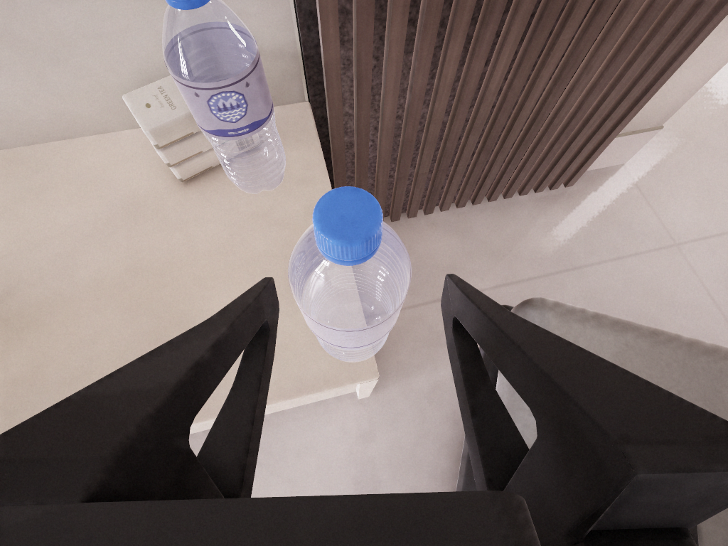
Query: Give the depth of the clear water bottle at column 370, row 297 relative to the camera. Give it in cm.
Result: approx. 16.2 cm
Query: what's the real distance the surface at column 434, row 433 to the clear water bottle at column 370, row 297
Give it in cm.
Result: approx. 46.7 cm
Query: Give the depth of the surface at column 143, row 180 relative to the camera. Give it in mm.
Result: approx. 378 mm
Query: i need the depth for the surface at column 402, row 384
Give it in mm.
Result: approx. 573 mm
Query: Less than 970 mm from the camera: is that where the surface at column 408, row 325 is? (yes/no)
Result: yes
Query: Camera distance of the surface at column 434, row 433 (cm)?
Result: approx. 54.6 cm
